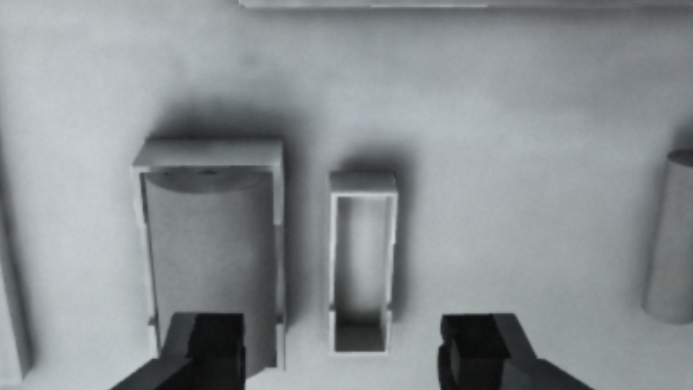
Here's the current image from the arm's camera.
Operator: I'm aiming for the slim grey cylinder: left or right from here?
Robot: right
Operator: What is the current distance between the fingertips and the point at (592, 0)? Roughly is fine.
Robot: ~4 inches
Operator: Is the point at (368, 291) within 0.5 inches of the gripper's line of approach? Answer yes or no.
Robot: no
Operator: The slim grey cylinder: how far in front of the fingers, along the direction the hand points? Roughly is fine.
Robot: ~2 inches
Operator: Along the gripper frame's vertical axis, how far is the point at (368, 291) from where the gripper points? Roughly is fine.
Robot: down by 1 inch
